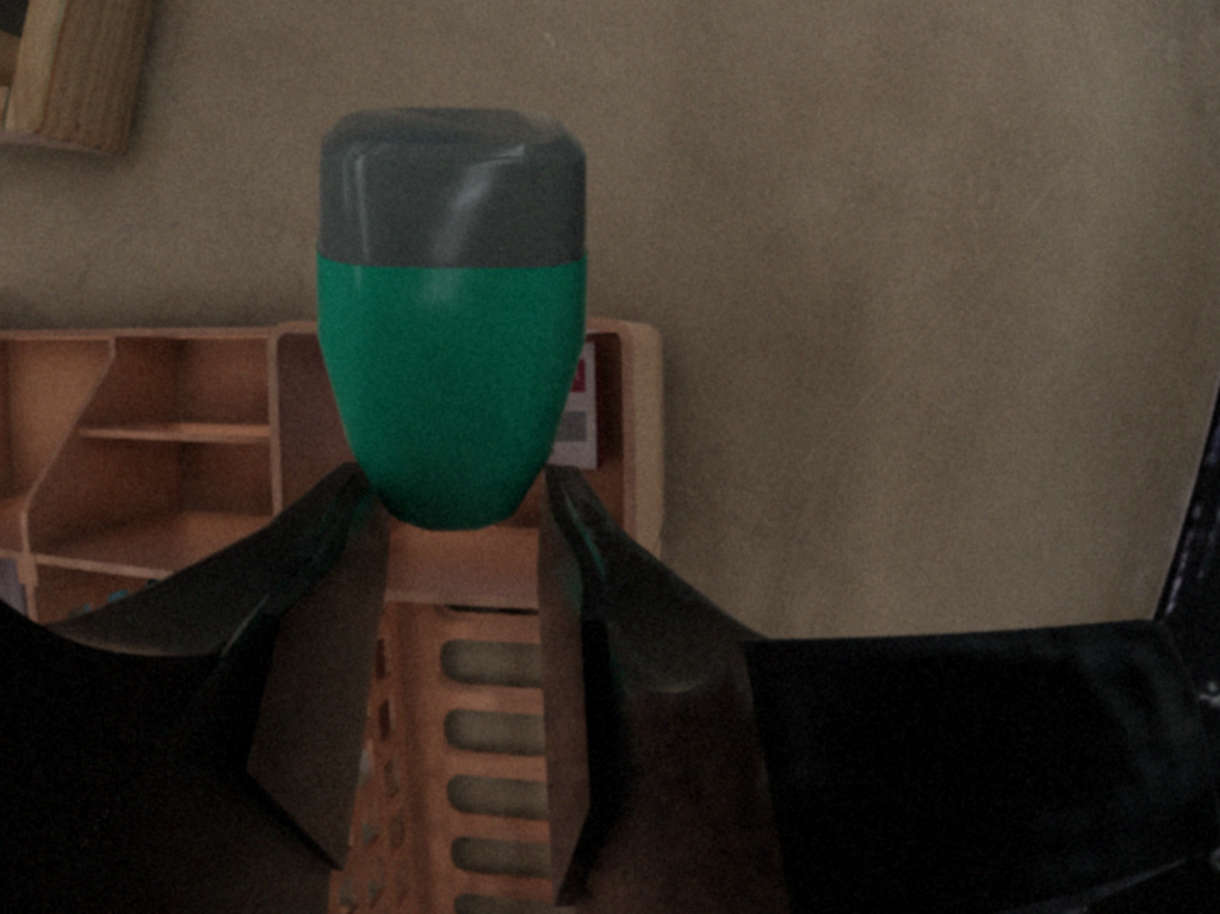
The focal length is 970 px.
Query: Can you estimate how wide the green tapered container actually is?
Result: 3.3 cm
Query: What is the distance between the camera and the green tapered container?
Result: 12.0 cm
